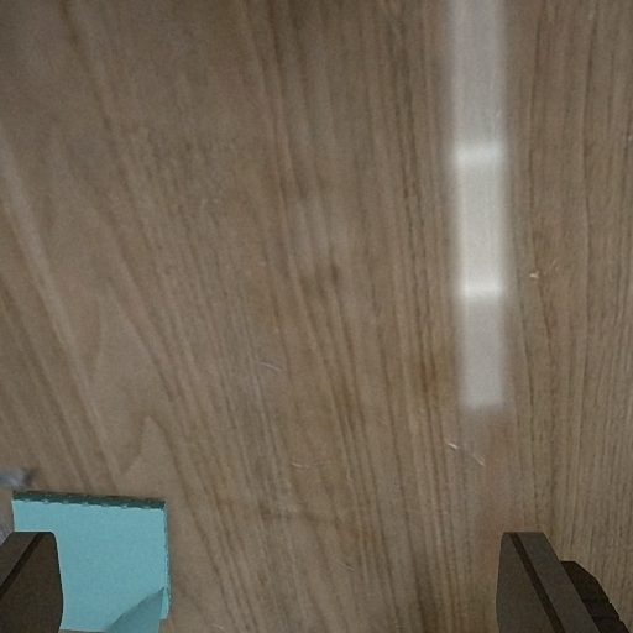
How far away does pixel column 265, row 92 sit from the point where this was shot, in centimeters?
24.6 centimeters
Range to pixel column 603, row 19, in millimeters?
233 millimeters
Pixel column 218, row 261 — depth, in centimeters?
27.9 centimeters
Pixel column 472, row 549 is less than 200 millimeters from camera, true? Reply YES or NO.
NO
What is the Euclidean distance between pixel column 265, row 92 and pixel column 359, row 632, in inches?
12.0 inches
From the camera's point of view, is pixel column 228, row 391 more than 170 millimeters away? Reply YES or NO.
YES
